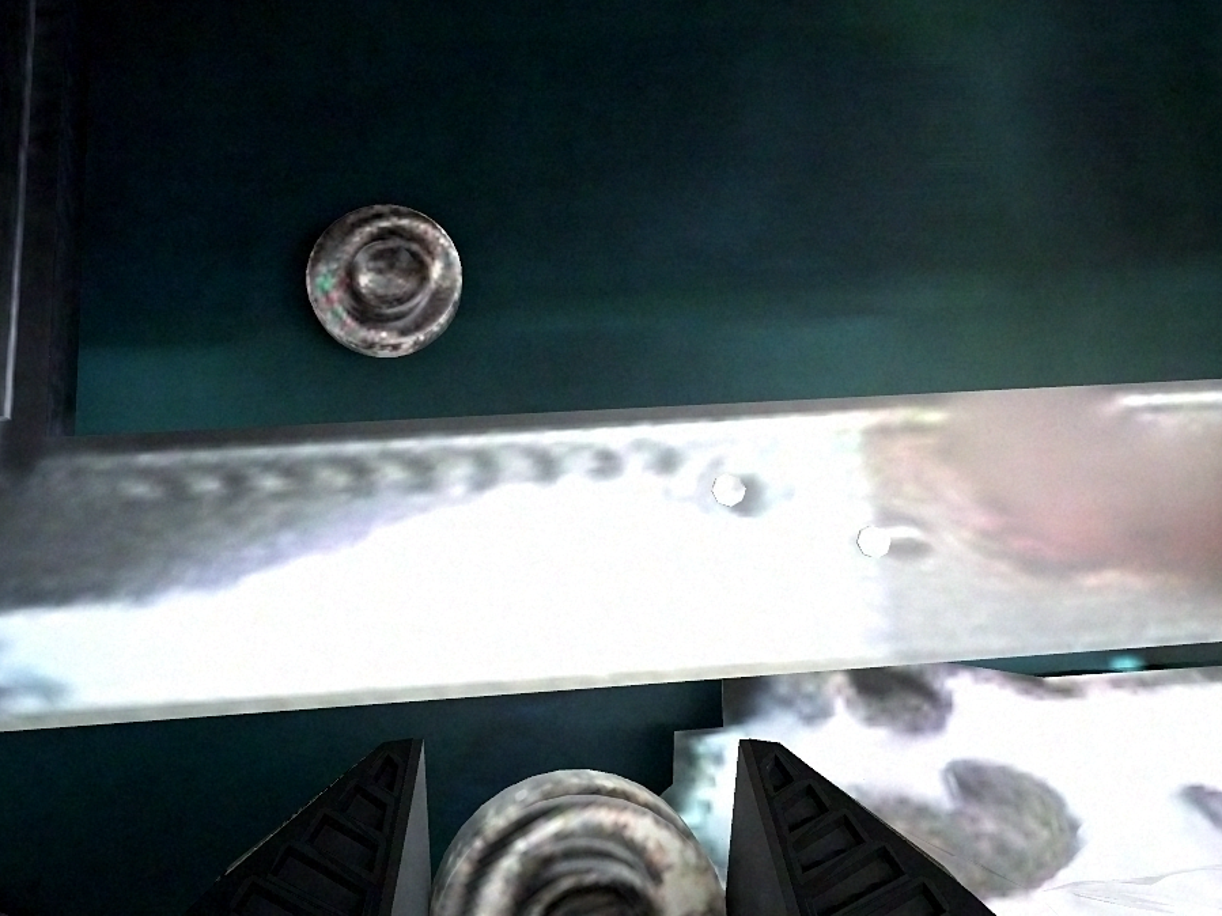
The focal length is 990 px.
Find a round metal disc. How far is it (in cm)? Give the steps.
Position in the image: (389, 273)
Endpoints: (305, 281), (462, 281)
Apparent span = 462 - 305 = 157 px
Physical span: about 3.5 cm
Distance = focal length * physical span / apparent span = 990 * 3.5 / 157 = 22.1 cm
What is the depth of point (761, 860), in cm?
9.7
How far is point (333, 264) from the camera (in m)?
0.224
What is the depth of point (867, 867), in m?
0.093
